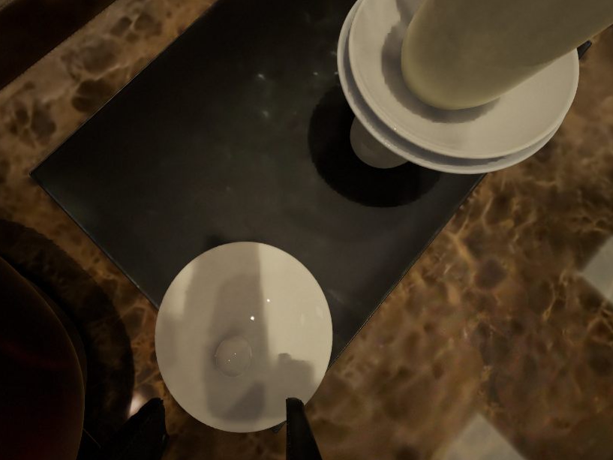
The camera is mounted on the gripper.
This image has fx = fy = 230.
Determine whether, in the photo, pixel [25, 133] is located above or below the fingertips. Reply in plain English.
Pixel [25, 133] appears above the fingertips in the photo.
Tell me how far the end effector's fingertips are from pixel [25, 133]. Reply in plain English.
The straight-line distance between the gripper tips and pixel [25, 133] is 39 centimetres.
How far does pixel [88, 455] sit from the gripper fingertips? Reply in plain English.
Distance from the claw tips to pixel [88, 455] is estimated at 26 centimetres.
